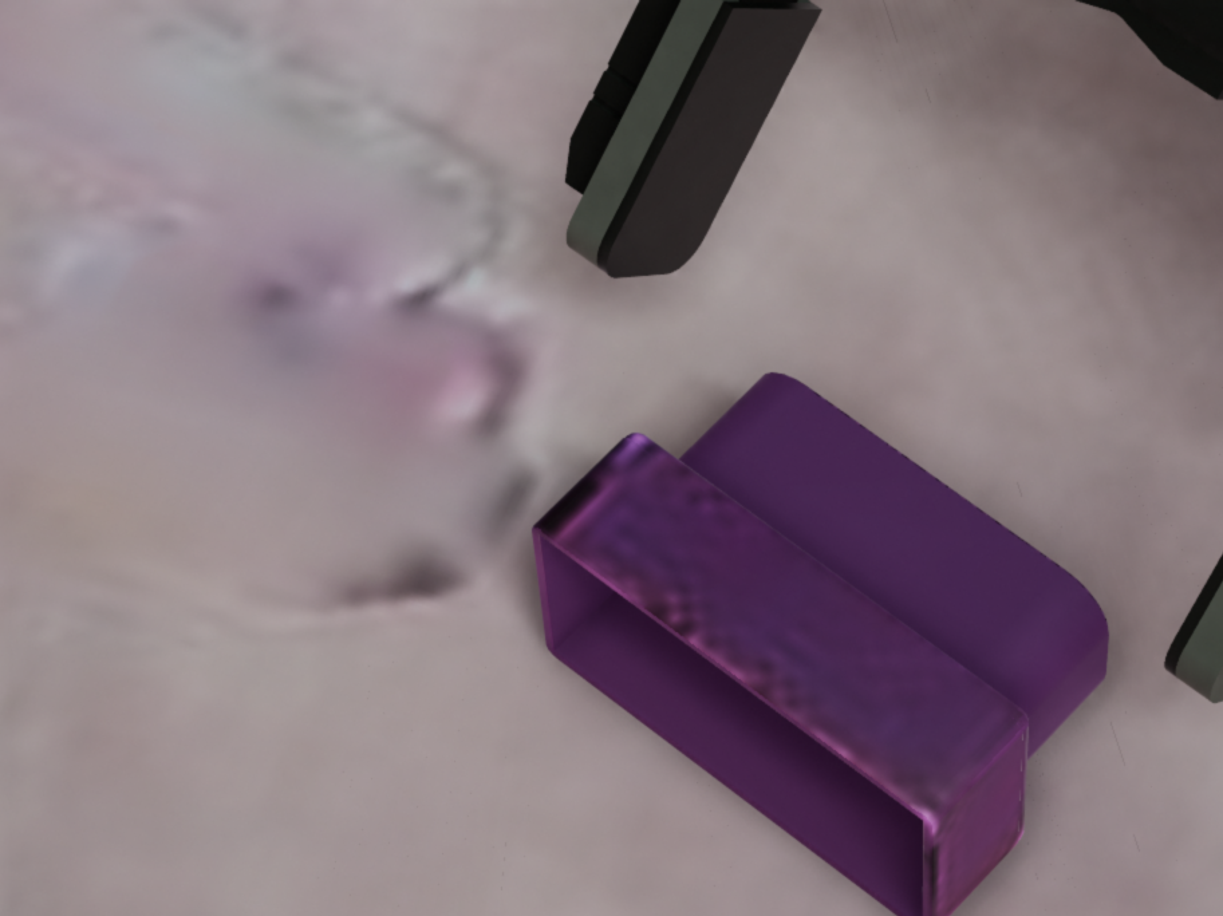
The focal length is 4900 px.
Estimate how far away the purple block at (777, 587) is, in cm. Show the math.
Physical size ≈ 6.5 cm
Opposite edges: (603, 456), (1026, 776)
Size in the image = sqrt((1026 - 603)^2 + (776 - 456)^2) = 530 px
Depth = focal length * physical size / size in the image = 4900 * 6.5 / 530 = 60.1 cm
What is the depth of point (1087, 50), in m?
0.664
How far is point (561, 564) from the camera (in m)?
0.602
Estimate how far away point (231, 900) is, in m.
0.602
